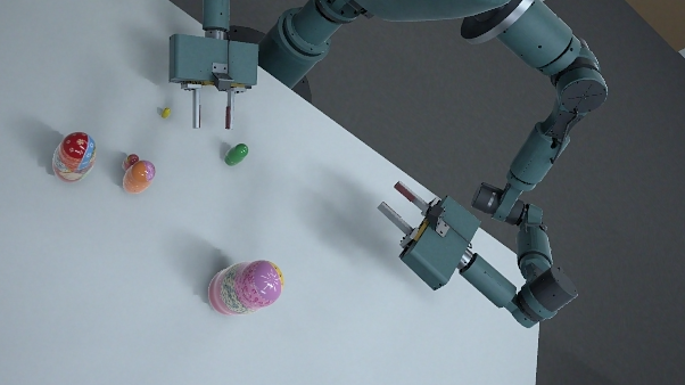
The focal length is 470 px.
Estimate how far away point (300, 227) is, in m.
0.92
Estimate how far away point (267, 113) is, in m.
0.98
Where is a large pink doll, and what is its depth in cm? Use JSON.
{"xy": [257, 293], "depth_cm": 65.4}
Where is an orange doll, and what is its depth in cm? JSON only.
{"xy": [135, 179], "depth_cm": 71.3}
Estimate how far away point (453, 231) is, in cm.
79.6
